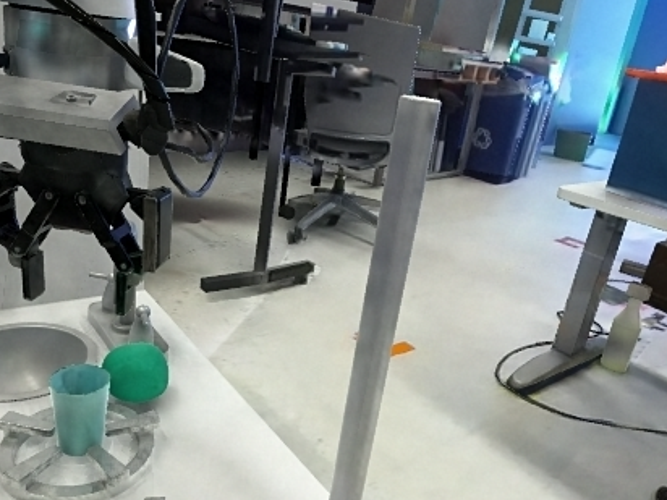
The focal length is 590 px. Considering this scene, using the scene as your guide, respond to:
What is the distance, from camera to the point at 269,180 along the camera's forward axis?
73.50 inches

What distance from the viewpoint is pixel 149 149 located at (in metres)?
0.33

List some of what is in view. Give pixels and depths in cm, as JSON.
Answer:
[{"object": "green ball", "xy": [141, 379], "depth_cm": 58.6}, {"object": "grey sink bowl", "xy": [10, 371], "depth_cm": 70.2}, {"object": "teal cup", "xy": [76, 382], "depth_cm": 52.4}]

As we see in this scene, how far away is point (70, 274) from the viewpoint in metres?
0.79

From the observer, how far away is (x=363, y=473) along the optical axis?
0.43 m

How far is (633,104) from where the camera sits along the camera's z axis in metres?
1.39

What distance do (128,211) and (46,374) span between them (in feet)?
0.77

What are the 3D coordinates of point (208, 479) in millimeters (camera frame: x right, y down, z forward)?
(-113, 206, 523)

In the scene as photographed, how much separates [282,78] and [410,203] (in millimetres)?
1491

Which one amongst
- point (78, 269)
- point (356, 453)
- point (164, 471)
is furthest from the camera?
point (78, 269)

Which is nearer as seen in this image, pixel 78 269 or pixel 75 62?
pixel 75 62

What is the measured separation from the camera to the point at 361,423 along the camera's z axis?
0.42 metres

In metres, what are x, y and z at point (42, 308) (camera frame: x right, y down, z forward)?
(-0.382, 0.077, 0.766)

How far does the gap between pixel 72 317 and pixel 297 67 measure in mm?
1188

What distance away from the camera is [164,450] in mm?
550

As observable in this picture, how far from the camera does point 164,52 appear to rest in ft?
1.07

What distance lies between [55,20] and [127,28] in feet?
0.15

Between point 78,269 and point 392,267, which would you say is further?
point 78,269
